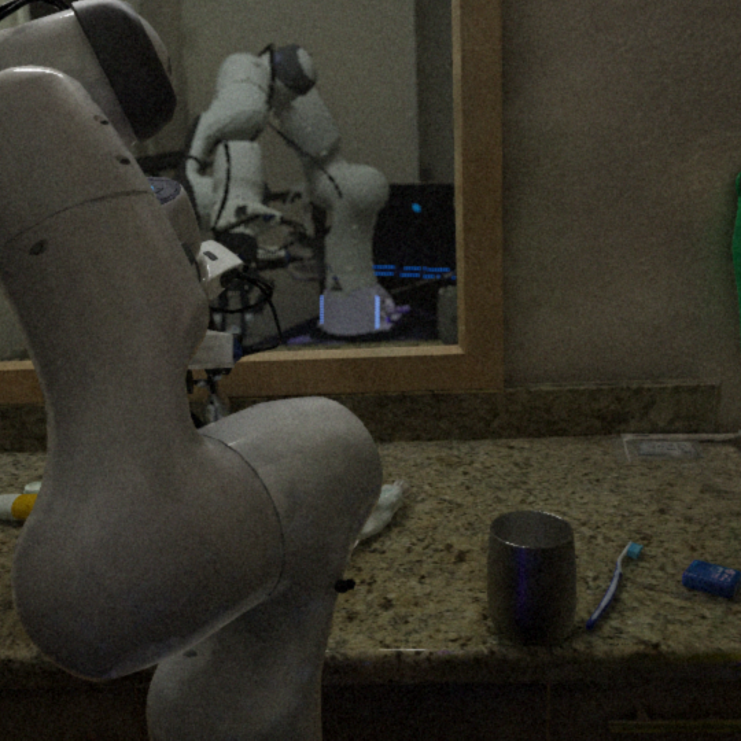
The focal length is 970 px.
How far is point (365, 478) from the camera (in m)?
0.613
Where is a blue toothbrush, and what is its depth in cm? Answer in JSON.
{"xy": [636, 552], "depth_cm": 107.9}
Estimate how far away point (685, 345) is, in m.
1.416
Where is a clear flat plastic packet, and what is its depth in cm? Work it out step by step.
Location: (622, 448)
Edges: (614, 450), (702, 450)
Span in pixels = 702 − 614 = 88 px
True span ≈ 11.8 cm
Distance from the camera = focal length × true span ÷ span in pixels = 970 × 11.8 ÷ 88 = 130.1 cm
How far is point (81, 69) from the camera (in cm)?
64.4
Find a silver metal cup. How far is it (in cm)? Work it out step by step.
Location: (526, 541)
Edges: (531, 510), (531, 647)
Span in pixels = 647 − 510 = 137 px
True span ≈ 13.1 cm
Distance from the camera = focal length × true span ÷ span in pixels = 970 × 13.1 ÷ 137 = 92.8 cm
